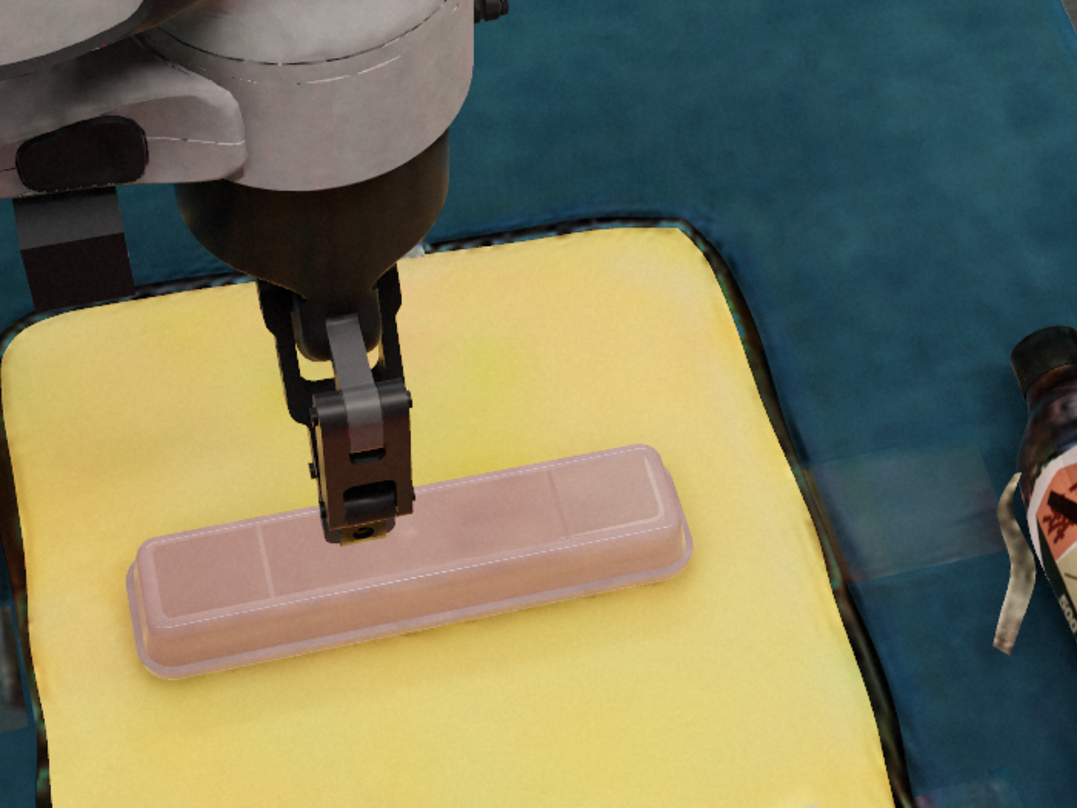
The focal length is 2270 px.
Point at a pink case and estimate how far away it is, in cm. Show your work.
Position in the image: (242, 564)
Endpoints: (138, 607), (675, 499)
Span in the image = √((675 − 138)² + (607 − 499)²) = 548 px
Physical span ≈ 19.3 cm
Distance = focal length × physical span / span in the image = 2270 × 19.3 / 548 = 79.9 cm
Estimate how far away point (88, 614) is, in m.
0.812
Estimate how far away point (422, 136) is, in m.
0.565
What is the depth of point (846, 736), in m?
0.797
